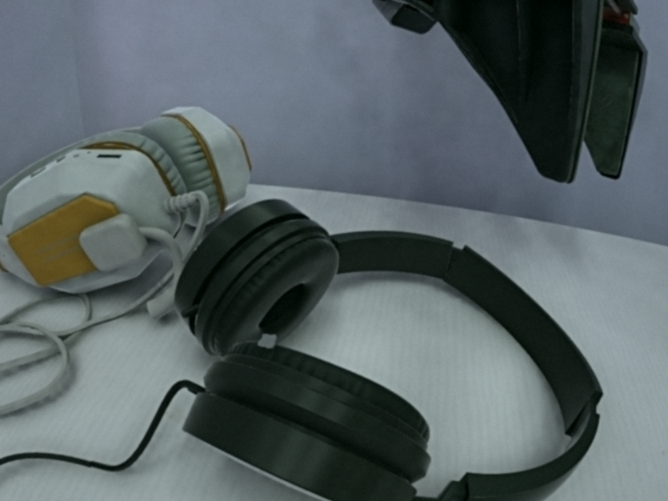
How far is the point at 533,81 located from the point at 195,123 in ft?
0.642

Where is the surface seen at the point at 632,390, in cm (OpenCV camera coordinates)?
(15.8, 7.0, 19.2)

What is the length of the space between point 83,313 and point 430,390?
192mm

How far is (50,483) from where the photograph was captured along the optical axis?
138 millimetres

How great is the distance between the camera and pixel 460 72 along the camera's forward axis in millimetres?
347

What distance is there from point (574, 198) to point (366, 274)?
0.793 feet

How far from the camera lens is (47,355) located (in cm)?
19.3

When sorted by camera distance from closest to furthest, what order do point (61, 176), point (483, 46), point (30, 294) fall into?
point (483, 46) → point (61, 176) → point (30, 294)

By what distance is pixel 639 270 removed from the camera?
291mm

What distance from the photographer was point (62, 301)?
0.773 feet

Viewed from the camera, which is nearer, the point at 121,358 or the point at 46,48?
the point at 121,358

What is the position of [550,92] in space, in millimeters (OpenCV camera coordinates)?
(83, -62, 152)

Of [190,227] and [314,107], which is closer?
[190,227]

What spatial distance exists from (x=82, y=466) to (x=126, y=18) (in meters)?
0.392

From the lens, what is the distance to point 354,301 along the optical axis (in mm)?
248

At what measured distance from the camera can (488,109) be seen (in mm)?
358

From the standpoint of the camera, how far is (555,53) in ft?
0.481

